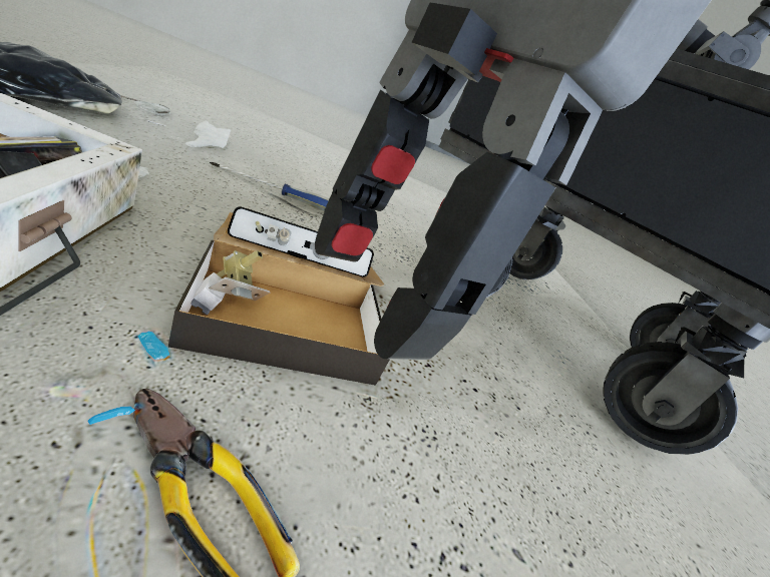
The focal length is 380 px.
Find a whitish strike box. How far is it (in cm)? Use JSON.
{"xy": [212, 299], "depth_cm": 38.8}
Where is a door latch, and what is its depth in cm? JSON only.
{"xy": [237, 269], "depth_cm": 40.3}
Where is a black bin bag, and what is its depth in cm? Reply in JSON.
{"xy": [41, 75], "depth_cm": 65.8}
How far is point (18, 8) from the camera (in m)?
1.18
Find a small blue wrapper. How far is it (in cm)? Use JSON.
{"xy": [148, 342], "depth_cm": 32.7}
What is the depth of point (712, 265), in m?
0.38
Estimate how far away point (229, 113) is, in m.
1.15
